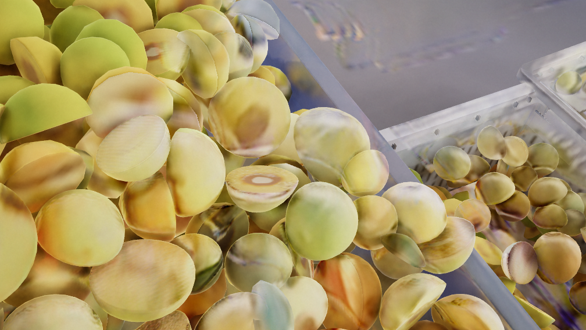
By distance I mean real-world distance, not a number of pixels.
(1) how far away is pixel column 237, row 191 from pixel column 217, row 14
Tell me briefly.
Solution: About 17.3 cm.
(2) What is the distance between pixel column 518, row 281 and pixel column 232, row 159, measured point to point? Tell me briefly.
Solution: Approximately 44.5 cm.
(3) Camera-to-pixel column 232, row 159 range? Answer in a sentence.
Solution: That's 51.8 cm.
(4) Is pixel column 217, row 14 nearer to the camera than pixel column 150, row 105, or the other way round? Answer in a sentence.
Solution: It's pixel column 150, row 105.
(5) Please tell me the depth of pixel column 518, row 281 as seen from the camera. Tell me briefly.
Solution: Somewhere near 76.6 cm.
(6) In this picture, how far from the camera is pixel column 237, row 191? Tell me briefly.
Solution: About 41.0 cm from the camera.
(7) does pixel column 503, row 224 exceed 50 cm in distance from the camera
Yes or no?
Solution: Yes.
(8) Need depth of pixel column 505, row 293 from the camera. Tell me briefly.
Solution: Approximately 47.6 cm.
